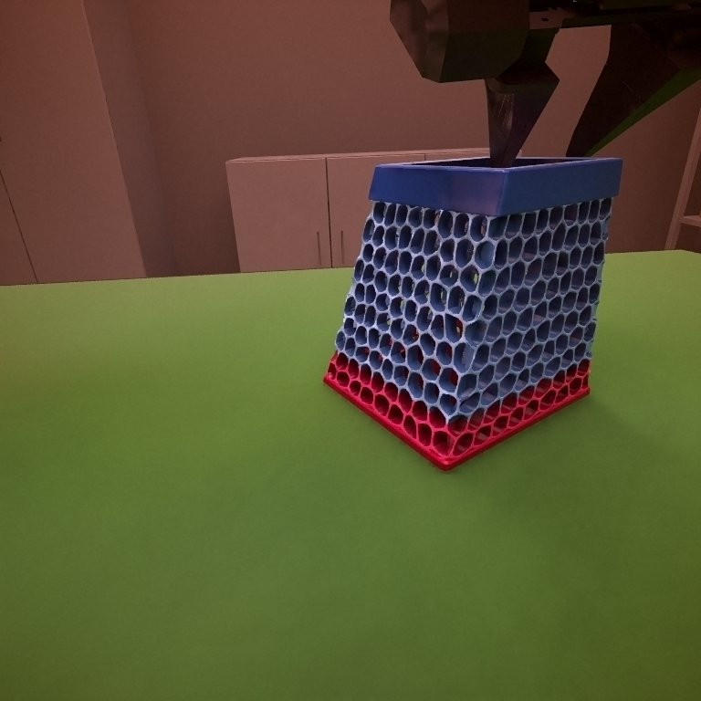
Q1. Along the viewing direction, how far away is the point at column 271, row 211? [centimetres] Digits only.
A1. 187.5

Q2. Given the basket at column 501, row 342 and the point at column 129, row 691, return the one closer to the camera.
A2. point at column 129, row 691

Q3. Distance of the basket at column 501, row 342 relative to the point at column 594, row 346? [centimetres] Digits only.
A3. 18.7

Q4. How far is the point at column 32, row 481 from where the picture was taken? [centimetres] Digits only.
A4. 24.7

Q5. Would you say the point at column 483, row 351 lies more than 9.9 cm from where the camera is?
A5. yes

